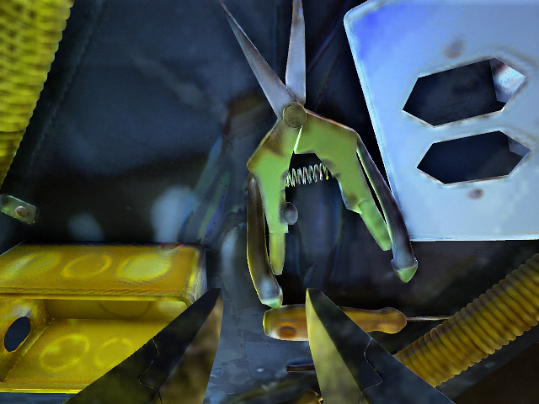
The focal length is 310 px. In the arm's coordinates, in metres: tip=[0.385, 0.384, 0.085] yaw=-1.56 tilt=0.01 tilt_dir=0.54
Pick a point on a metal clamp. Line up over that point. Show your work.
Metal clamp: pixel (18, 206)
Where the gripper would land: (266, 220)
Error right in the picture ≈ -0.131 m
Error up in the picture ≈ 0.009 m
Picture right, in the arm's axes = (cos(yaw), sin(yaw)) = (cos(-1.56), sin(-1.56)) = (0.011, -1.000)
Picture up, in the arm's axes = (-sin(yaw), cos(yaw)) = (1.000, 0.011)
Move = error right × picture right + error up × picture up = -0.131 × (0.011, -1.000) + 0.009 × (1.000, 0.011) = (0.008, 0.131) m
Target = tip + move = (0.385, 0.384) + (0.008, 0.131) = (0.393, 0.515) m
Distance to move = √(0.008² + 0.131²) = 0.131 m
Lined up before the move (within 0.02 m)? 0.131 ≥ 0.02, so no
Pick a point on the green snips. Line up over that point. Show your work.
Green snips: pixel (288, 136)
Where the gripper would land: (266, 220)
Error right in the picture ≈ 0.011 m
Error up in the picture ≈ 0.049 m
Picture right, in the arm's axes = (cos(yaw), sin(yaw)) = (cos(-1.56), sin(-1.56)) = (0.011, -1.000)
Picture up, in the arm's axes = (-sin(yaw), cos(yaw)) = (1.000, 0.011)
Move = error right × picture right + error up × picture up = 0.011 × (0.011, -1.000) + 0.049 × (1.000, 0.011) = (0.049, -0.010) m
Target = tip + move = (0.385, 0.384) + (0.049, -0.010) = (0.434, 0.374) m
Distance to move = √(0.049² + (-0.010)²) = 0.050 m
Lined up before the move (within 0.02 m)? 0.050 ≥ 0.02, so no
